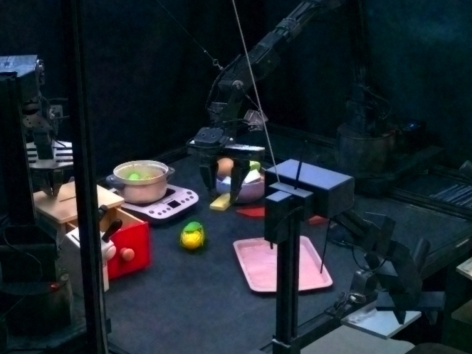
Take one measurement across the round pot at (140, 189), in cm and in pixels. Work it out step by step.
True size ≈ 12.9 cm
Edges: (106, 181), (167, 181)
Size in the image = 167 - 106 = 61 px
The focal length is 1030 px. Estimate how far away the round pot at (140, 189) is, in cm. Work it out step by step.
Distance from the camera = focal length * true size / size in the image = 1030 * 12.9 / 61 = 217.8 cm
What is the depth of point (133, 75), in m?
2.36
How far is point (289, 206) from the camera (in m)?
1.23
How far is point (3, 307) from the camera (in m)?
1.67
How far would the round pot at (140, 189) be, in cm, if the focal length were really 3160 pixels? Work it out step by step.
Distance from the camera = focal length * true size / size in the image = 3160 * 12.9 / 61 = 668.3 cm
